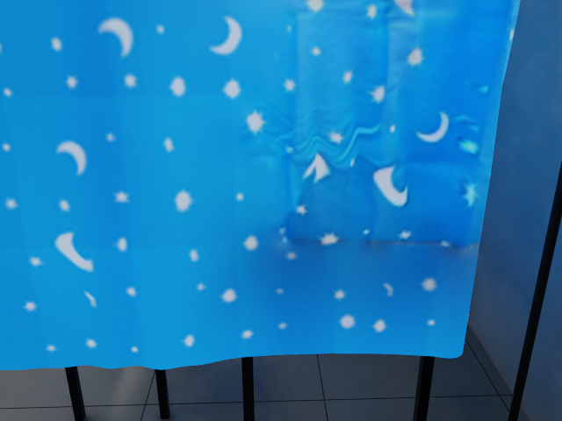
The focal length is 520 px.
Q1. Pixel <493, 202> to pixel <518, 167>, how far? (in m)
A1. 0.23

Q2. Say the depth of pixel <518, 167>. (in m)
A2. 1.74

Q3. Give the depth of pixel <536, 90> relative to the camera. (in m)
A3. 1.61

